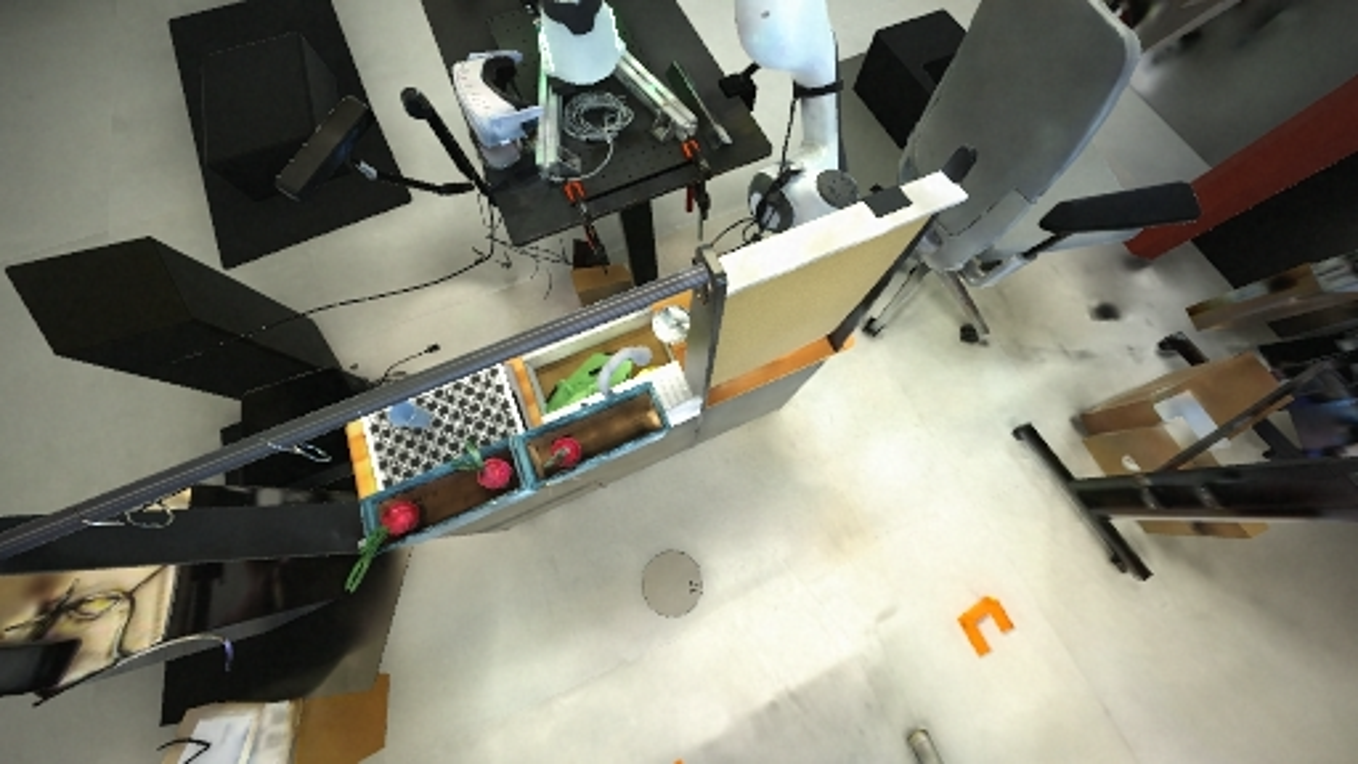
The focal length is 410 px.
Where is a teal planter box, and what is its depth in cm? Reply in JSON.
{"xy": [441, 502], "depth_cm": 73.5}
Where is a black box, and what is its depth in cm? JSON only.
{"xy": [179, 303], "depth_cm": 103.8}
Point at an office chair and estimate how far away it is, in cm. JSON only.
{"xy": [1043, 126], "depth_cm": 78.2}
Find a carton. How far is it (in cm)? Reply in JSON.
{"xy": [1202, 396], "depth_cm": 124.2}
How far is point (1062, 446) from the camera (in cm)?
143.2
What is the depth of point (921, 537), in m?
1.345
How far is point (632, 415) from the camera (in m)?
0.782
